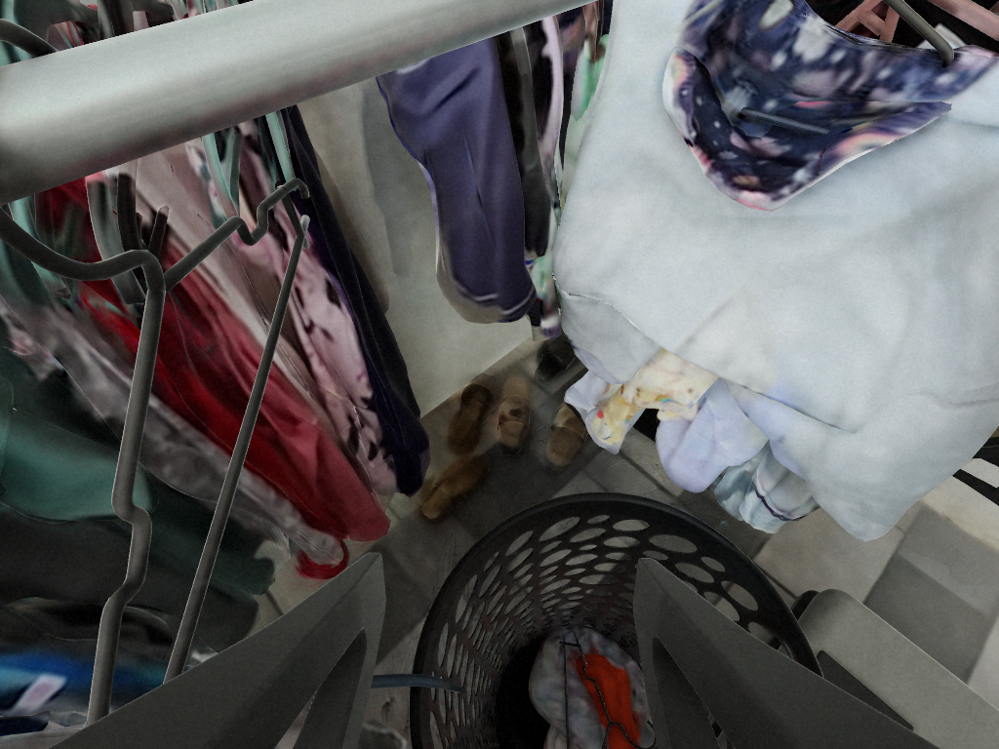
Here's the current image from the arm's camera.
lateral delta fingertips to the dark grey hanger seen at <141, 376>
11.0 cm to the left
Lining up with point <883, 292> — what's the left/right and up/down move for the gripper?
25.9 cm to the right, then 0.5 cm up
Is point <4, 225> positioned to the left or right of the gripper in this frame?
left
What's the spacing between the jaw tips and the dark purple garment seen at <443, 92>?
about 40.0 cm
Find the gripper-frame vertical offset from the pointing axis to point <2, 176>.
8.0 cm up
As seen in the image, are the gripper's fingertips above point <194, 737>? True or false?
true
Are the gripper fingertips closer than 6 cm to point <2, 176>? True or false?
false
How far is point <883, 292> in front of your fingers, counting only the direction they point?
about 28.1 cm
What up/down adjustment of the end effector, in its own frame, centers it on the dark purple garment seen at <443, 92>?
14.3 cm up
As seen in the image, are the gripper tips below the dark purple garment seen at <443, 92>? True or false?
true
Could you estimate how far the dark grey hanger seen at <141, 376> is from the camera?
about 15.6 cm
